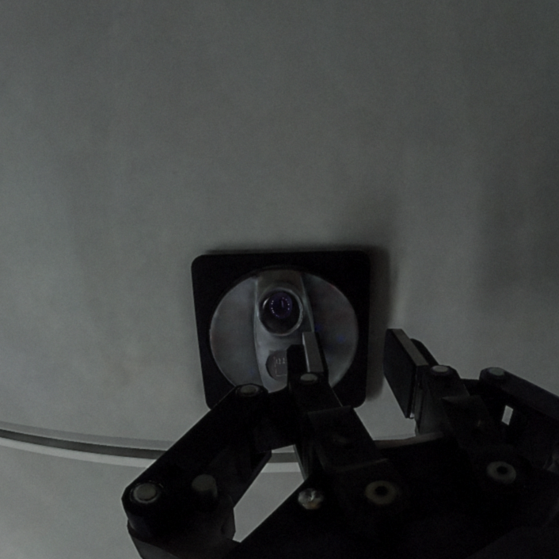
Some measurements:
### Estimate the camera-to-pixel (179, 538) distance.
It's roughly 70 millimetres from the lens.

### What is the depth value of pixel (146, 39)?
It's about 164 millimetres away.

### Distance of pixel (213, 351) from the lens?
About 198 millimetres from the camera.

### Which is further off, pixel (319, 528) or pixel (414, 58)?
Pixel (414, 58).

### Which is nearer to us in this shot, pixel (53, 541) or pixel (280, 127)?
Pixel (280, 127) is closer.

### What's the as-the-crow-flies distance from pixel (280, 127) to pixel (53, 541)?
Straight line: 369 millimetres.

